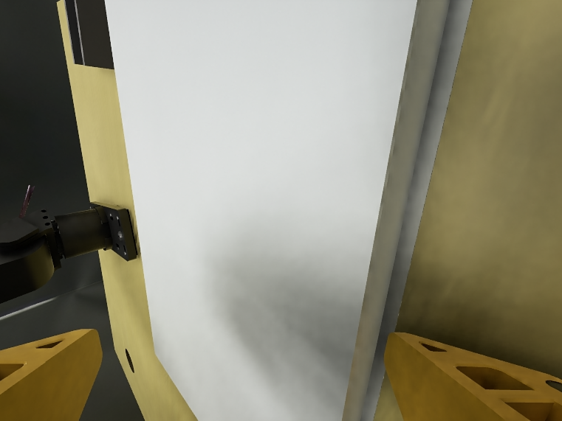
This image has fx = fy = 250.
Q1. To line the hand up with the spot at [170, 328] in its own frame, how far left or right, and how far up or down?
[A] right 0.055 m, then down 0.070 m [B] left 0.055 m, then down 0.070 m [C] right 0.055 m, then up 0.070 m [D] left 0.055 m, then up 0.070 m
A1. B

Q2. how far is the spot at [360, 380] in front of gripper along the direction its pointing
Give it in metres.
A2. 0.007 m

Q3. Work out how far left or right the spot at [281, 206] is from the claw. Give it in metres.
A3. Right 0.012 m

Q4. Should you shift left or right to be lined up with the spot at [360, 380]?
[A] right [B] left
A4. A

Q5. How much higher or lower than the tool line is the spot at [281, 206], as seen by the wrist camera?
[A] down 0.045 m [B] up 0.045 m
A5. B

